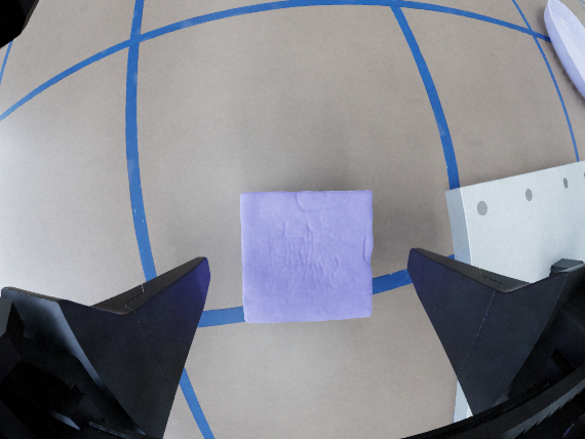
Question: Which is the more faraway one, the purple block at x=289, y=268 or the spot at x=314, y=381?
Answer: the spot at x=314, y=381

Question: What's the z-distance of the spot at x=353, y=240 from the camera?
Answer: about 11.8 centimeters

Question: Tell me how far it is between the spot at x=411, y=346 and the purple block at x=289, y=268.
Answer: about 13.9 centimeters

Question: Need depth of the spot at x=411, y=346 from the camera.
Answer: about 18.1 centimeters

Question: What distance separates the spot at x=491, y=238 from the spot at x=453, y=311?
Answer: about 12.9 centimeters

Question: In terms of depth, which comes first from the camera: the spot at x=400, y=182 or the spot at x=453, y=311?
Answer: the spot at x=453, y=311

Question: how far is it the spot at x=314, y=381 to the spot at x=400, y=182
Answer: about 16.1 centimeters

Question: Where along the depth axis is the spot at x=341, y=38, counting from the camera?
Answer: about 17.9 centimeters

